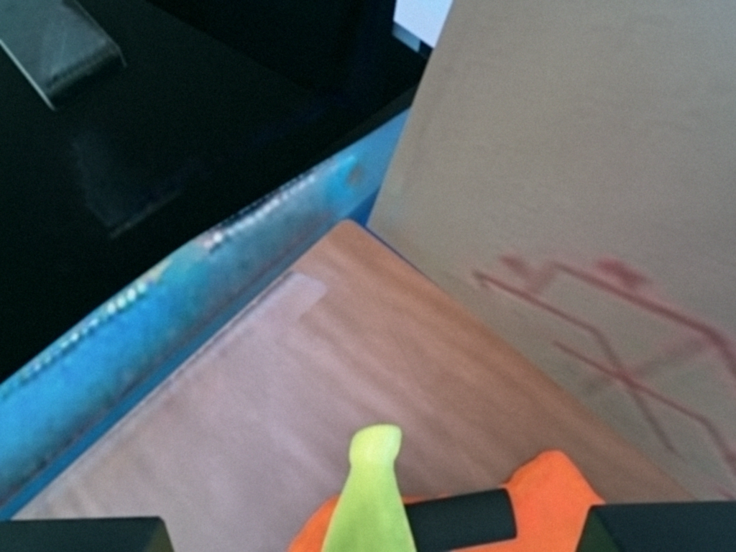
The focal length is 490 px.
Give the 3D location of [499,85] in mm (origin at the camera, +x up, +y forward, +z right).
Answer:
(62, 161, 43)

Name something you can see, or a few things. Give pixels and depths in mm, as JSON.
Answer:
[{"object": "yellow-green toy banana", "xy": [372, 517], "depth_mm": 135}]

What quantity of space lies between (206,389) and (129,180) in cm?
15.1

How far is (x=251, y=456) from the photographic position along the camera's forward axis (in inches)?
7.83

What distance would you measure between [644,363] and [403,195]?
118mm

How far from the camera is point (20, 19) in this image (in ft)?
1.047

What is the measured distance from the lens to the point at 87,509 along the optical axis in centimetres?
18.5

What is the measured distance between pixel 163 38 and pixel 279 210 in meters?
0.192

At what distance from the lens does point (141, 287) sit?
22.6cm

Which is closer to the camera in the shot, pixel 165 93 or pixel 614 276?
pixel 614 276

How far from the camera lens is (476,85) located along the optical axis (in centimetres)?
16.7

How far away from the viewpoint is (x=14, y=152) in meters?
0.293

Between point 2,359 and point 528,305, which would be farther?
point 2,359

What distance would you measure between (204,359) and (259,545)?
7.8 cm

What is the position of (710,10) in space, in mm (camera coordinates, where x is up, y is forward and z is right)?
(61, 113, 79)

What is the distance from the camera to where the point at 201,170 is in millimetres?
299

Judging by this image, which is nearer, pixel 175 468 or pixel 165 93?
pixel 175 468

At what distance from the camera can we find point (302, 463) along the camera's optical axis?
0.200 m
